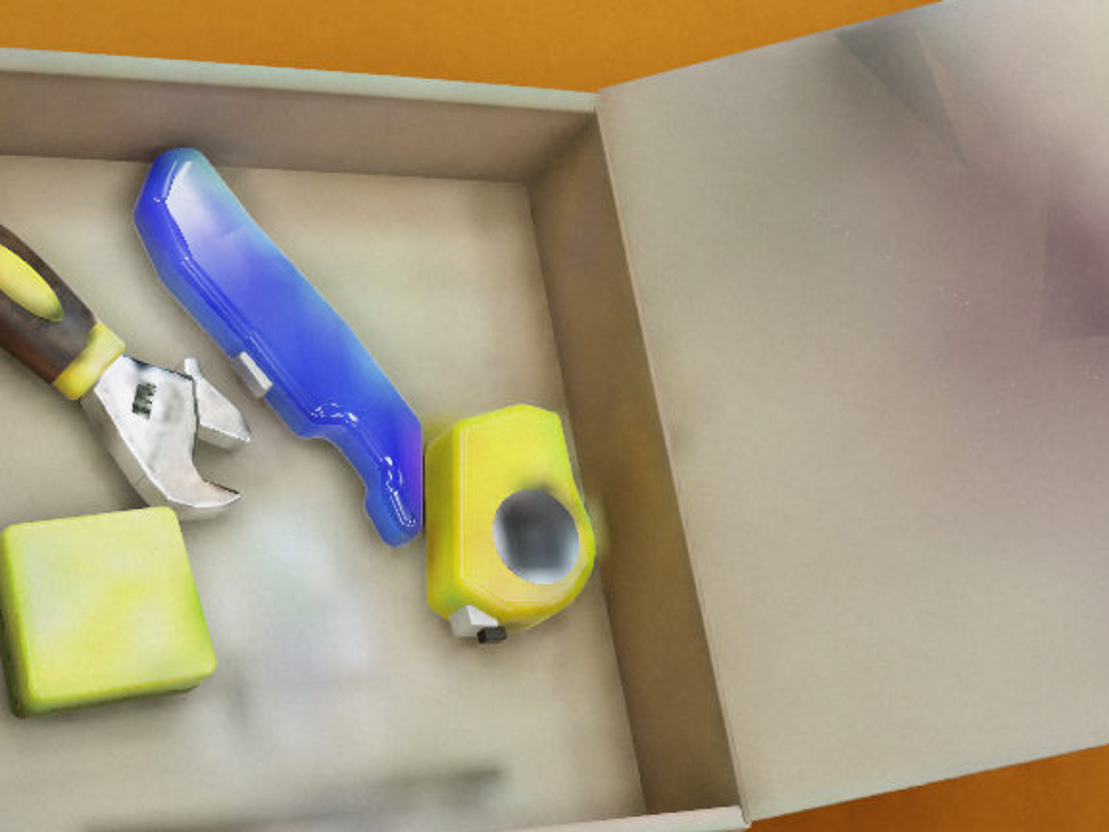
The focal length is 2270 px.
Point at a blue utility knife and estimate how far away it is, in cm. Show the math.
Pixel: (310, 358)
Edge pixels: (146, 178), (422, 502)
Span in the image = sqrt((422 - 146)^2 + (502 - 178)^2) = 426 px
Physical span ≈ 13.2 cm
Depth = focal length * physical span / span in the image = 2270 * 13.2 / 426 = 70.3 cm
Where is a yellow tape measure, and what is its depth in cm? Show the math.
Pixel: (510, 485)
Edge pixels: (467, 419), (527, 628)
Span in the image = sqrt((527 - 467)^2 + (628 - 419)^2) = 217 px
Physical span ≈ 6.8 cm
Depth = focal length * physical span / span in the image = 2270 * 6.8 / 217 = 71.1 cm
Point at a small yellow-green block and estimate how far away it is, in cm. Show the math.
Pixel: (73, 650)
Edge pixels: (84, 516), (116, 705)
Span in the image = sqrt((116 - 84)^2 + (705 - 516)^2) = 192 px
Physical span ≈ 5.4 cm
Depth = focal length * physical span / span in the image = 2270 * 5.4 / 192 = 63.8 cm
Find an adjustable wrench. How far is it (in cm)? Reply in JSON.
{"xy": [6, 289], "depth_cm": 66.4}
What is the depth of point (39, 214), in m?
0.700
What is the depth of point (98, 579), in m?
0.638
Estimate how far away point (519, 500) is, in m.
0.709
